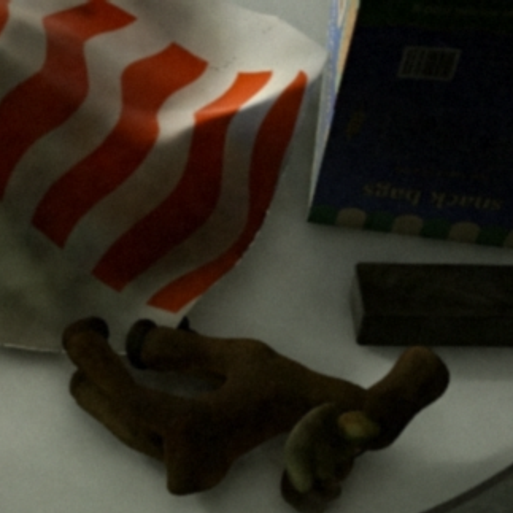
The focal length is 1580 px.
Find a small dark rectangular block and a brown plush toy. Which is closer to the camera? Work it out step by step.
Small dark rectangular block: at (507, 312), depth ≈ 105.6 cm
Brown plush toy: at (191, 432), depth ≈ 95.0 cm
Compare the depths: 95.0 < 105.6
Closer: brown plush toy
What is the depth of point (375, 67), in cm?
100.3
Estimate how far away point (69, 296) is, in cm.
103.2
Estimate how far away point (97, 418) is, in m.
0.991
